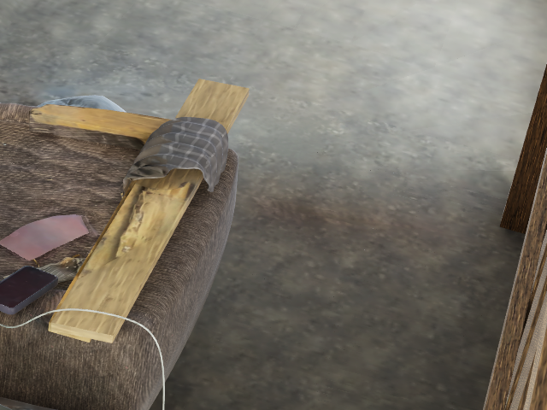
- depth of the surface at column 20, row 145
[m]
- around 4.19 meters
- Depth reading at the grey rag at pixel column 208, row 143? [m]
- around 4.05 meters
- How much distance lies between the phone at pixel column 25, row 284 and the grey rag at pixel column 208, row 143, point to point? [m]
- around 0.59 meters
